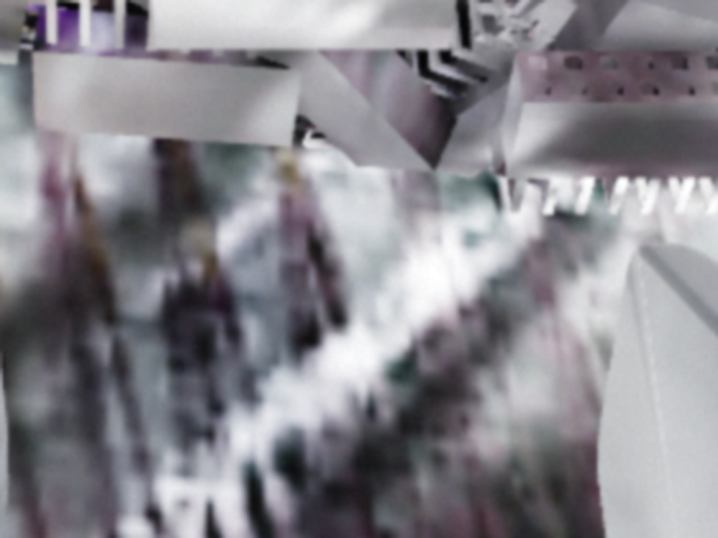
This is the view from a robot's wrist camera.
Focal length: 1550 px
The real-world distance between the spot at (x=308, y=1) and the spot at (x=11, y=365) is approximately 3.6 cm.
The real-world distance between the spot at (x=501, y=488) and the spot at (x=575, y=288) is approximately 2.2 cm.
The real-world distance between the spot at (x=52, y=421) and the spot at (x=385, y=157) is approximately 3.5 cm.
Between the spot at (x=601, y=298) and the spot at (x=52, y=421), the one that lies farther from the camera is the spot at (x=601, y=298).
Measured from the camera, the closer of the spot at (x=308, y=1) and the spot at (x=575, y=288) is the spot at (x=308, y=1).
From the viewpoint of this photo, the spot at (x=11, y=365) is 11.7 cm away.
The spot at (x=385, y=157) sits 12.7 cm from the camera.
